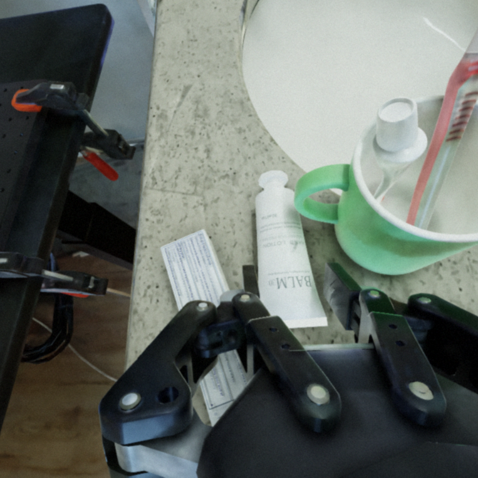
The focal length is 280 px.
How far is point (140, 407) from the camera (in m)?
0.072
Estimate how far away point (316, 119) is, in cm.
38.8
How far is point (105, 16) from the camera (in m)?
0.417
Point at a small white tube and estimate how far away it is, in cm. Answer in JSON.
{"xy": [391, 168], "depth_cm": 13.7}
